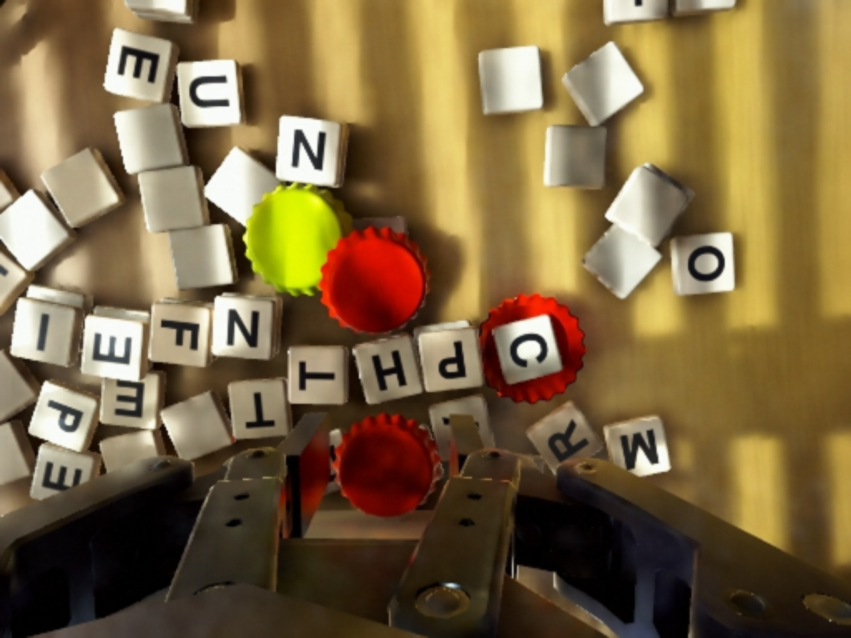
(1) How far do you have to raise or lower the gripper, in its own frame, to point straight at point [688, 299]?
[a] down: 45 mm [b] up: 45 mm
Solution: b
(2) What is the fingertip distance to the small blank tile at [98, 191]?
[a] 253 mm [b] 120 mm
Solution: b
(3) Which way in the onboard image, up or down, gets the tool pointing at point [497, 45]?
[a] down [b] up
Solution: b
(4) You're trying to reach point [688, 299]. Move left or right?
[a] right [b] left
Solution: a
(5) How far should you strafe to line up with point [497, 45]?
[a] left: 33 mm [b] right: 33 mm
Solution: b
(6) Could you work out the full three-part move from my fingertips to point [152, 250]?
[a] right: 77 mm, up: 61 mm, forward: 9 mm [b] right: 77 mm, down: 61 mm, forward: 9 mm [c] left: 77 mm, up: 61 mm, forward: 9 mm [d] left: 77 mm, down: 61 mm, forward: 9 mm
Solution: c
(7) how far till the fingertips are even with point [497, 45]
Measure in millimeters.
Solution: 11 mm.
